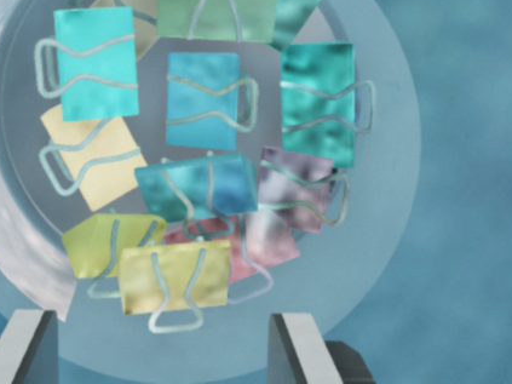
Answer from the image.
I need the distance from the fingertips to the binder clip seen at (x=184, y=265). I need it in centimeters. The gap is 6.2 cm.
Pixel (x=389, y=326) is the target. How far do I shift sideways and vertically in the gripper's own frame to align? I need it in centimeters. Shift 6.4 cm right and 3.1 cm down.
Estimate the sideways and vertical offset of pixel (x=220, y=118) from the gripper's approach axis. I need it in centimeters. You'd move 1.4 cm right and 3.3 cm up.
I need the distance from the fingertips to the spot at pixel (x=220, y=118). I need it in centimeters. The gap is 8.8 cm.
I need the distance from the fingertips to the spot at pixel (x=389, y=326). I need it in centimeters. The gap is 12.1 cm.
